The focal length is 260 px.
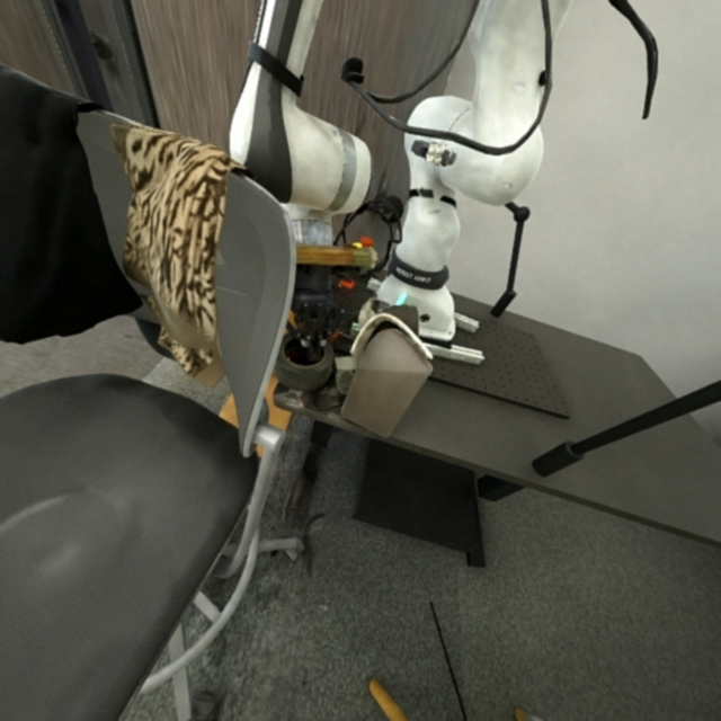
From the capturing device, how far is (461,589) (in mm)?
1052

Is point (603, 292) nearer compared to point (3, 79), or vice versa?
point (3, 79)

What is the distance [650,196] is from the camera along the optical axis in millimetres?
932

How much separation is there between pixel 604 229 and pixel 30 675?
171.8 cm

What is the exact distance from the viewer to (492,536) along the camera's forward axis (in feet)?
3.980

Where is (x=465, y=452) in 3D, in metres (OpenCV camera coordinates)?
(0.196, 0.171, 0.491)

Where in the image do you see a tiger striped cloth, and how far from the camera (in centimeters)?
[174,168], 24.0 centimeters

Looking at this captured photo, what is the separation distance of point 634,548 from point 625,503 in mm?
1406

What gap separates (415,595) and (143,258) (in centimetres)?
131.6

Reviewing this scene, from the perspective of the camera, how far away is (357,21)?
671 millimetres

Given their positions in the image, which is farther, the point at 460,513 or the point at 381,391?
the point at 460,513

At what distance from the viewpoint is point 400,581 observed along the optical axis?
1.022m

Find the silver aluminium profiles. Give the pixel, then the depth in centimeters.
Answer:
(465, 356), 63.4 centimeters

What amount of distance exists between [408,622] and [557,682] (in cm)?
56.7

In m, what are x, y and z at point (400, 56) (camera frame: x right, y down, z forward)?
(0.105, -0.797, 0.692)

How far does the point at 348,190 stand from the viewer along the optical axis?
34.7 cm

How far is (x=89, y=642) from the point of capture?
0.983 ft

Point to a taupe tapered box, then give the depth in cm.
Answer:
(374, 404), 42.0 cm

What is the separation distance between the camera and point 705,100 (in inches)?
30.05

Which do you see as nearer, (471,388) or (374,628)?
(471,388)
